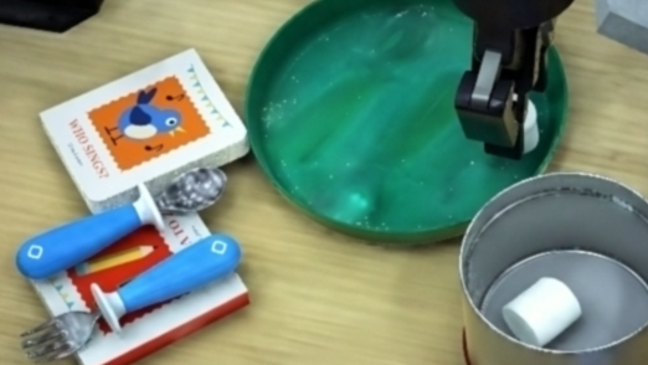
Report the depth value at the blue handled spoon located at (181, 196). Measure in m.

Approximately 1.54 metres.

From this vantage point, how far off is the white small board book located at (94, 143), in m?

I'd estimate 1.57 metres.

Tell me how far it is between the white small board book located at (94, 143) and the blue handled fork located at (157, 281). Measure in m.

0.11 metres or so.

